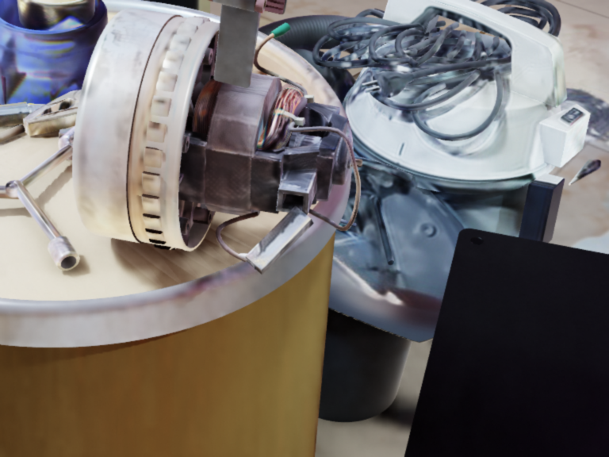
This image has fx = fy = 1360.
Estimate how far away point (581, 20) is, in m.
2.406
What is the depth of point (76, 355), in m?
0.844
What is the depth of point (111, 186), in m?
0.796
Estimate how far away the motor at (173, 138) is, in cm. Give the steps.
Real span ≈ 16.9 cm
Endpoints: (74, 129), (354, 156)
Apparent span = √((354 - 74)² + (156 - 129)²) = 281 px
Distance = focal length · real span / apparent span = 1360 · 16.9 / 281 = 81.8 cm
